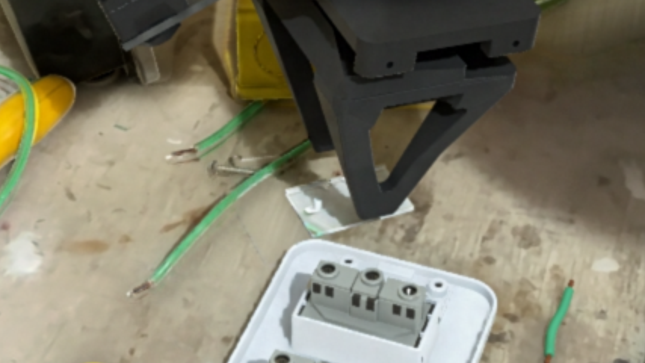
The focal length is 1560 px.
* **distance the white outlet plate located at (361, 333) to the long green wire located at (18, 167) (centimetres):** 15.9
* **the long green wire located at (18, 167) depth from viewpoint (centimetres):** 60.0
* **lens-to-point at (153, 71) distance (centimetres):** 65.4
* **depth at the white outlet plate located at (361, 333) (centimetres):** 53.0
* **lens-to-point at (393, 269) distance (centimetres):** 57.1
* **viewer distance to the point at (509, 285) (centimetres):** 57.7
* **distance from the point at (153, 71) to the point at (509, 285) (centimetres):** 17.9
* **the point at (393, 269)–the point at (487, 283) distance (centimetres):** 3.5
